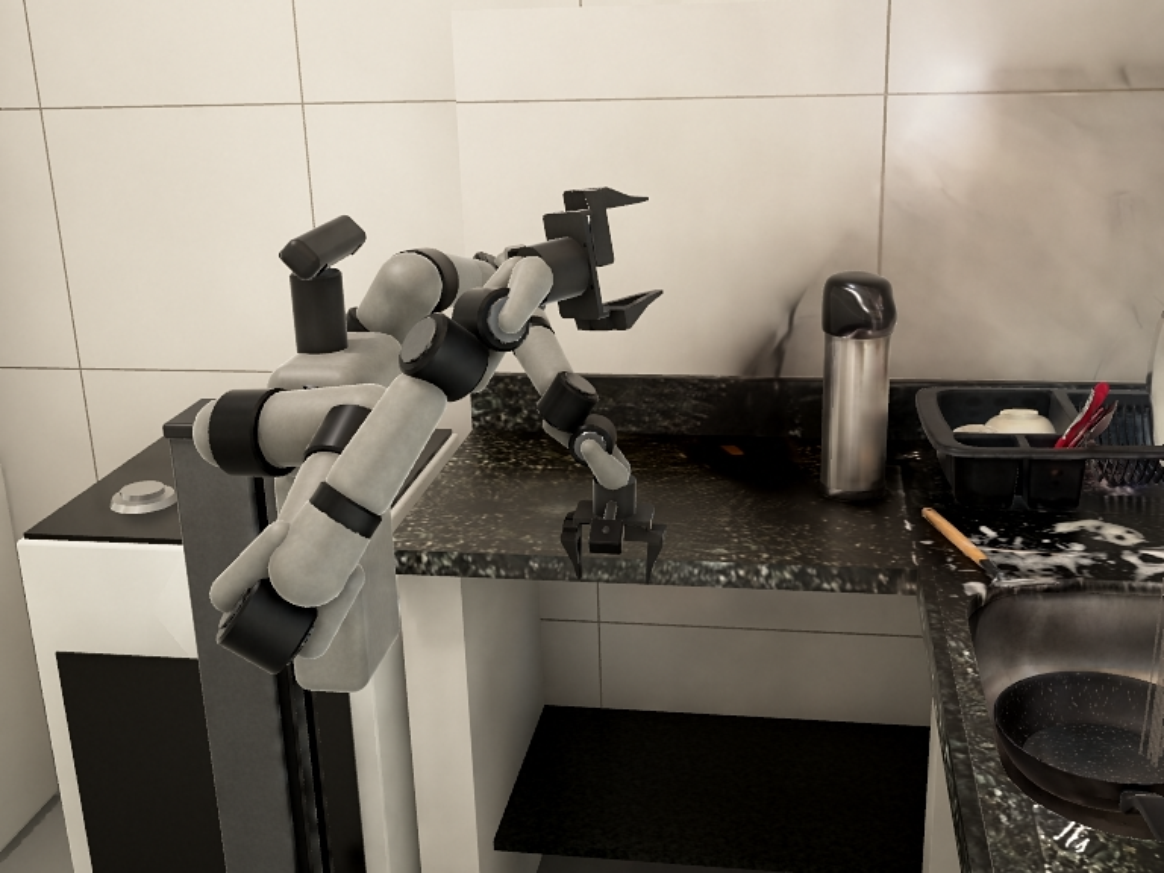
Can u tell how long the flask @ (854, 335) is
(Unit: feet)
~1.2ft
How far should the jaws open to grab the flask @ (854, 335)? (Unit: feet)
~0.3ft
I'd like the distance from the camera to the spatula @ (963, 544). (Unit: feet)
~6.4ft
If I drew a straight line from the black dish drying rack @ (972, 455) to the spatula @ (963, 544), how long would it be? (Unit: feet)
~0.6ft
